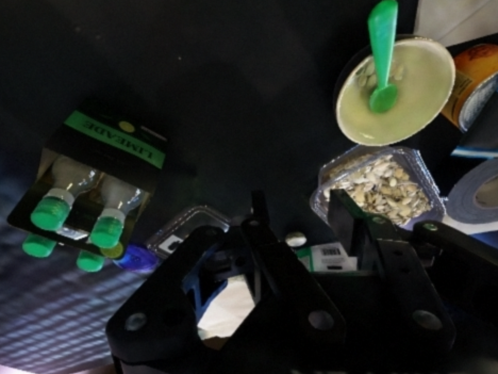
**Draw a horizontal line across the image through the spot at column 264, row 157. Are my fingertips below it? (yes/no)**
Yes.

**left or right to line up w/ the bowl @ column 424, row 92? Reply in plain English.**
To reach the bowl @ column 424, row 92, the hand has to go right.

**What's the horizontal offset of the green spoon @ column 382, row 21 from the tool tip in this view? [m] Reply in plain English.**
Measured sideways from the fingers, the position of the green spoon @ column 382, row 21 is 0.076 m to the right.

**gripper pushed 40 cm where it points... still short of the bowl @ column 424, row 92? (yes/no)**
No.

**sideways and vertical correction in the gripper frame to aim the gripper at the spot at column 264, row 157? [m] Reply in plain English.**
The alignment correction needed for the spot at column 264, row 157 in the gripper frame is 0.003 m to the right and 0.045 m down.

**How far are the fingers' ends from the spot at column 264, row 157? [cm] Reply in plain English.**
The Euclidean distance from the gripper fingertips to the spot at column 264, row 157 is 25.3 cm.

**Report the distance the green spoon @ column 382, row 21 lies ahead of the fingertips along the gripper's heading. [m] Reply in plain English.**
To be level with the green spoon @ column 382, row 21, the gripper must still advance 0.098 m.

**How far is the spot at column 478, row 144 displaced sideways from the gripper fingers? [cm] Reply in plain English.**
The left-right offset of the spot at column 478, row 144 with respect to the end effector is 23.3 cm to the right.

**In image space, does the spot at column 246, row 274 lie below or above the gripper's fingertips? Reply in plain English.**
In the frame, the spot at column 246, row 274 is below the gripper's fingertips.

